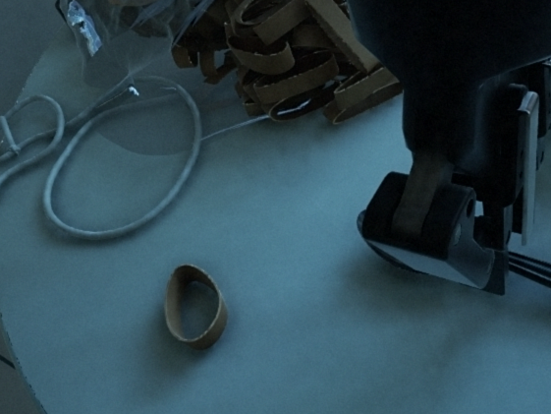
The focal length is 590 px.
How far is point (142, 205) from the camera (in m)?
0.369
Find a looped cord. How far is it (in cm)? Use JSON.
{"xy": [58, 165], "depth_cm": 40.9}
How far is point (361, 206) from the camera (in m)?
0.323
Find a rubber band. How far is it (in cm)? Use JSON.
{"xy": [176, 280], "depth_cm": 30.9}
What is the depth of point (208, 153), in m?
0.385
